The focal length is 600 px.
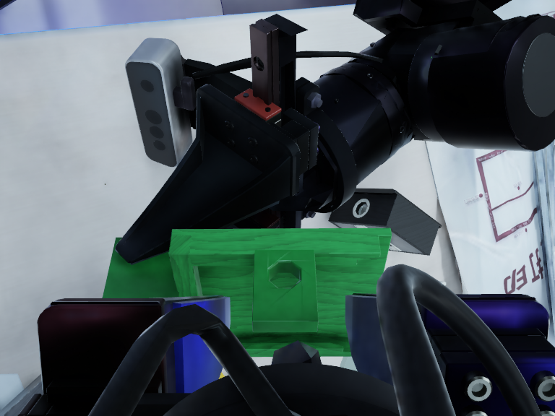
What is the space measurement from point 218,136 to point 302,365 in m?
0.190

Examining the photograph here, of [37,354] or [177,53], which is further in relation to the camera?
[37,354]

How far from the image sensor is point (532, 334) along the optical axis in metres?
0.126

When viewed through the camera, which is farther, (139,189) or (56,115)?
(139,189)

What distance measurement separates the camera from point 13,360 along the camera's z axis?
372mm

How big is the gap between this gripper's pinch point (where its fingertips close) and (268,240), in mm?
27

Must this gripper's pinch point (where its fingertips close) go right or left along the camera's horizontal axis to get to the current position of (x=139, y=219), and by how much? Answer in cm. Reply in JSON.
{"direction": "left", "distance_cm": 6.1}

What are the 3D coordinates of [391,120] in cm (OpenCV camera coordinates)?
(5.7, -4.4, 30.3)

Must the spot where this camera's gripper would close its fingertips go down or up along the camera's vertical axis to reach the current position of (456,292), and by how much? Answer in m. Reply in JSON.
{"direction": "down", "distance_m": 0.058}

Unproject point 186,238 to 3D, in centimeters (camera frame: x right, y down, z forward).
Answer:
(-3.4, 1.1, 22.2)

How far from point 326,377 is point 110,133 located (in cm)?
34.2

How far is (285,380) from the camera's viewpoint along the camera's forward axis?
93 mm

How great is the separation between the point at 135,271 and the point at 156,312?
11.8cm

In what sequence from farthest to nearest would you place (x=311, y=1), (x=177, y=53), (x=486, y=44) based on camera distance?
(x=311, y=1) → (x=177, y=53) → (x=486, y=44)

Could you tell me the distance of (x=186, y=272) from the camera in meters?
0.226

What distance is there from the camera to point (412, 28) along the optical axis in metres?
0.337

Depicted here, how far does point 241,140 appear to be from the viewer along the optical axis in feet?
0.860

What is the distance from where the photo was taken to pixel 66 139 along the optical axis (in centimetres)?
38.7

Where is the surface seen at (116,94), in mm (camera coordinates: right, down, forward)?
(-109, -77, 406)

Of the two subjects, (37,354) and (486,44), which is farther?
(37,354)

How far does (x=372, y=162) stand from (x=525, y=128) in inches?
2.88

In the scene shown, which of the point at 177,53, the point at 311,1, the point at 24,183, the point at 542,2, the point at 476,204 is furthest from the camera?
the point at 311,1

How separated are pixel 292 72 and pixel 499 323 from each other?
0.156m

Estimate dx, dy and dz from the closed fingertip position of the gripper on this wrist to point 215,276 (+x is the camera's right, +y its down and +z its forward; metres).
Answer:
(-0.028, -0.006, 0.036)

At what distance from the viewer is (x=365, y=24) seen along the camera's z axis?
0.549 meters

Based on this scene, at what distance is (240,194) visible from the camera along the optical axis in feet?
0.798

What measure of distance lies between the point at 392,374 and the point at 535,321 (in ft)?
0.312
